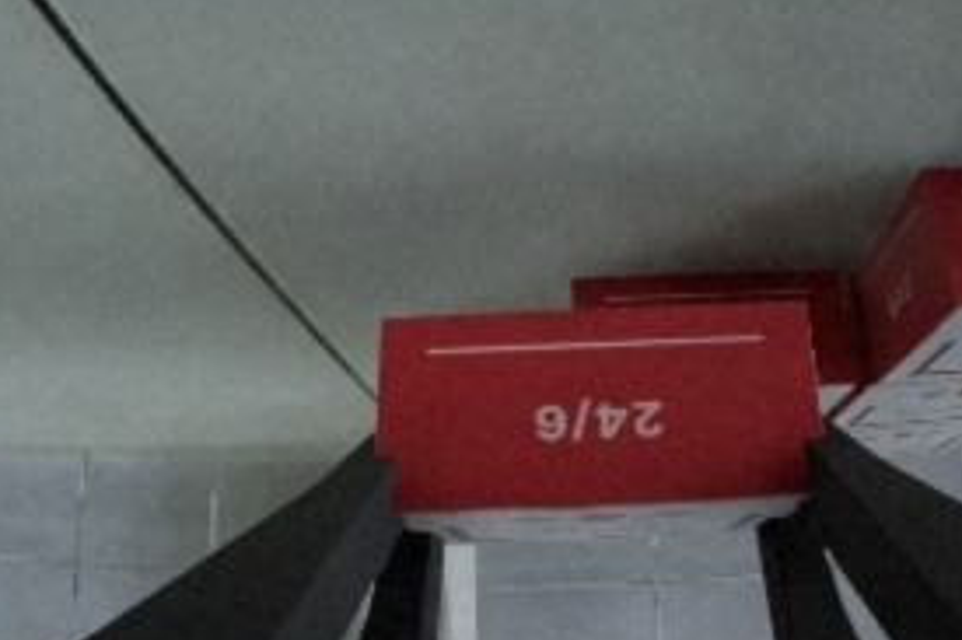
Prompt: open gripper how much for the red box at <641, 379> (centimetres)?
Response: 5

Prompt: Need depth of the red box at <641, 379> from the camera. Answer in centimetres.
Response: 9

